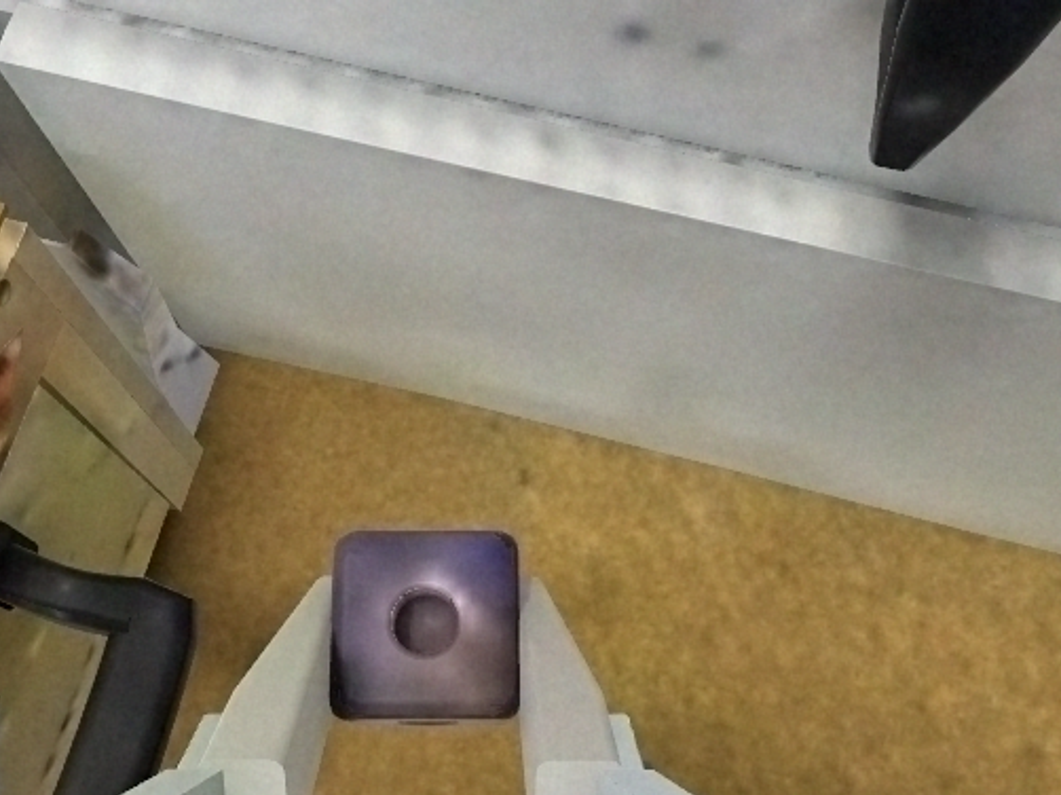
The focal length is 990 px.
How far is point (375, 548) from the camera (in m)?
0.180
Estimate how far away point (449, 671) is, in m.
0.174
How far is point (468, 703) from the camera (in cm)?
17.3
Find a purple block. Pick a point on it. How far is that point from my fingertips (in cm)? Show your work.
Where the fingertips would meet: pixel (429, 617), depth ≈ 20.0 cm
Purple block: pixel (389, 654), depth ≈ 17.5 cm
Ahead = object depth − fingertip depth = 17.5 − 20.0 = -2.5 cm
Right of the fingertips ≈ -0.6 cm
Down from the fingertips ≈ 0.4 cm
Distance = √(ahead² + right² + down²) = √((-2.5)² + (-0.6)² + 0.4²) = 2.6 cm
